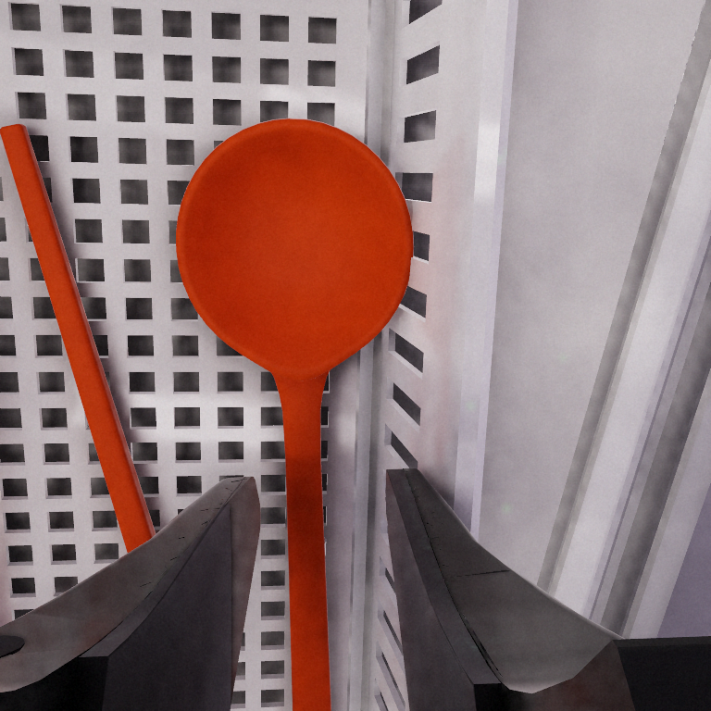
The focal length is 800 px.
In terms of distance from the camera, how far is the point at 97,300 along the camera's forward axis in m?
0.159

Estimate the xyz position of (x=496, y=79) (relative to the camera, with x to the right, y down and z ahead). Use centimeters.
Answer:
(2.0, -3.9, 11.3)

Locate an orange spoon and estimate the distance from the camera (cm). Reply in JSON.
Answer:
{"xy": [266, 222], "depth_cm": 14.9}

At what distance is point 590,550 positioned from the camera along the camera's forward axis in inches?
7.88

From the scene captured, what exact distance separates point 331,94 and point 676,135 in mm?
86

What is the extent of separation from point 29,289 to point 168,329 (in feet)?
0.086

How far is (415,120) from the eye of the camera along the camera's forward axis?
0.157m

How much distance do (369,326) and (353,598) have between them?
6.4 centimetres

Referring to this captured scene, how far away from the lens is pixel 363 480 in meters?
0.170

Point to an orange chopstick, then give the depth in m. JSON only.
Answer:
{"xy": [98, 402], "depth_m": 0.151}

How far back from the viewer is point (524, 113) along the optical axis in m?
0.159

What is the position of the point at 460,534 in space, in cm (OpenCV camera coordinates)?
(1.4, 2.4, 10.8)

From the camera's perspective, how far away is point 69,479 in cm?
16.8

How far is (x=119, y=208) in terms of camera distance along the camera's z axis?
148 millimetres

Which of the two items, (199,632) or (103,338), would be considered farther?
(103,338)

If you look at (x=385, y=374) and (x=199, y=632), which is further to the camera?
(x=385, y=374)

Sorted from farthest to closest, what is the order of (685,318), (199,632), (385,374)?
(685,318)
(385,374)
(199,632)

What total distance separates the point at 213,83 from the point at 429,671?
4.13 inches

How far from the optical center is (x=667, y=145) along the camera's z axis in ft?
0.605
